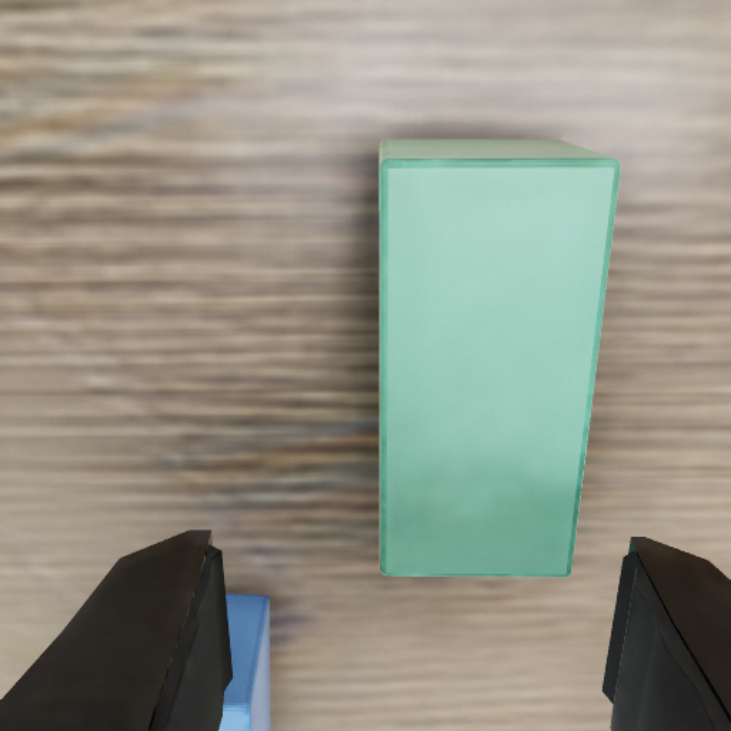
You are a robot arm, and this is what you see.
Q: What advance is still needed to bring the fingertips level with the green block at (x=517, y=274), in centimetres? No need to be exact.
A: 1 cm
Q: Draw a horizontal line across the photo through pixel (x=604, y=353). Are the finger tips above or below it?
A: Below
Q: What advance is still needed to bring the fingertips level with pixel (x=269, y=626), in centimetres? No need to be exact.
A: 4 cm
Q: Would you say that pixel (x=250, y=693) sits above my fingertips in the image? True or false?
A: False
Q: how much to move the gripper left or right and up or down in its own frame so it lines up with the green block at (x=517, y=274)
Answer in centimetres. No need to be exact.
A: 1 cm right, 4 cm up
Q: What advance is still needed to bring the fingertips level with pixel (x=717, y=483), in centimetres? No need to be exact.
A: 4 cm
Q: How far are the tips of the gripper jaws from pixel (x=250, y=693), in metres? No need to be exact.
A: 0.04 m
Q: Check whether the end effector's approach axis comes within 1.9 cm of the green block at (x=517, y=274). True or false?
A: False
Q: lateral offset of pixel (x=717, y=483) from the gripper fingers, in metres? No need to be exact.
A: 0.06 m right
